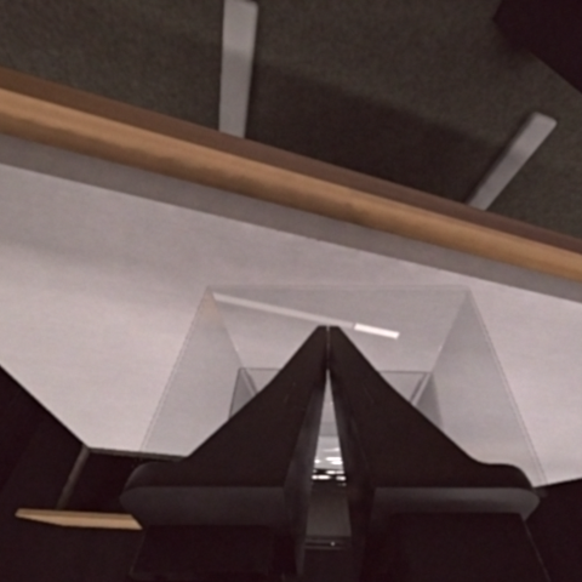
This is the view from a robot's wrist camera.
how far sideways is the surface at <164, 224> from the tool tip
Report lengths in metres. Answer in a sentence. With respect to the gripper tips, the lateral displacement of the surface at <164, 224> is 0.077 metres to the left.
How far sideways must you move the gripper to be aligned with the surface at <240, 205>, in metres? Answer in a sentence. The TCP must translate sideways to align with the surface at <240, 205>, by 0.042 metres to the left.
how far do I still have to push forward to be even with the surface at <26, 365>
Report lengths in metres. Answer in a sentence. The axial distance from the jaws to the surface at <26, 365> is 0.094 metres.
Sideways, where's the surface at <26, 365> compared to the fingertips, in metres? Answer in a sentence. For the fingers to line up with the surface at <26, 365>, the hand should shift 0.255 metres to the left.
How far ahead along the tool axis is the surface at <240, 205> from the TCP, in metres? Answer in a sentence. Along the tool axis, the surface at <240, 205> sits beyond the tool tip by 0.057 metres.
